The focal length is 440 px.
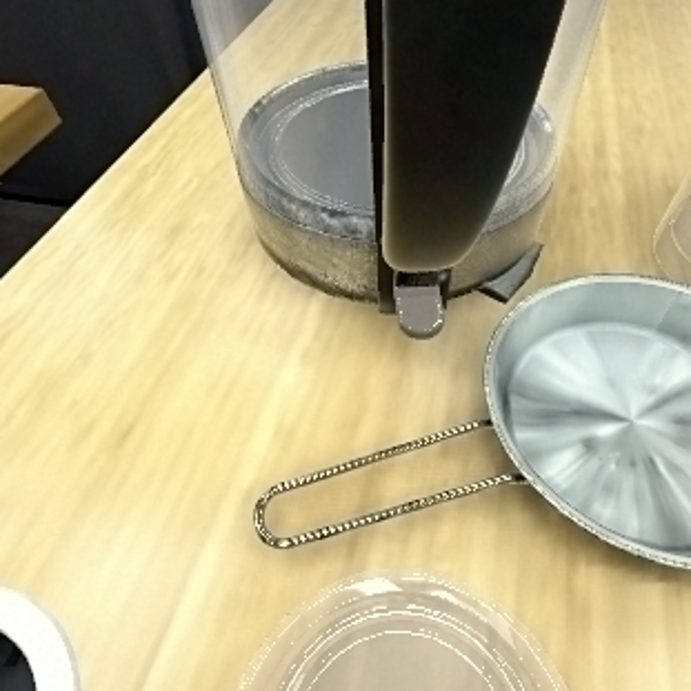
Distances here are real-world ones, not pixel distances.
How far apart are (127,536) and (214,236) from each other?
0.524ft

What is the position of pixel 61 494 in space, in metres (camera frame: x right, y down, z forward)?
(-0.101, 0.056, 0.164)

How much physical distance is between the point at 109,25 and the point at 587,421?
4.675ft

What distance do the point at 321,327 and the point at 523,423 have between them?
0.098m

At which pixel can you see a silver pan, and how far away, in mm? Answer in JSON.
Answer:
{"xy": [627, 445], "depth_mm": 153}

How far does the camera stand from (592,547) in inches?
5.18

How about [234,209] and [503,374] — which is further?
[234,209]

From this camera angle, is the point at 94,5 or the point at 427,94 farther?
the point at 94,5

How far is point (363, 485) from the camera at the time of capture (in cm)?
15.5

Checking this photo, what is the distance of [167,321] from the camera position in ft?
0.714

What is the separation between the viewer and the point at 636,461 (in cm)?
14.9

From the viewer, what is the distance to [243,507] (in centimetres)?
15.3

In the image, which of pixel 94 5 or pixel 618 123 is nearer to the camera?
pixel 618 123

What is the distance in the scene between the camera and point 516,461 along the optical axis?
13.3 centimetres

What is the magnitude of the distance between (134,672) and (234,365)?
0.114m

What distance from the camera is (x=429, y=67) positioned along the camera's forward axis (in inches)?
3.25

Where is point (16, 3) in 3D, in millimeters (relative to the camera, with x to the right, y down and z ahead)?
(-739, -752, 1255)

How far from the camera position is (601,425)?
160 millimetres
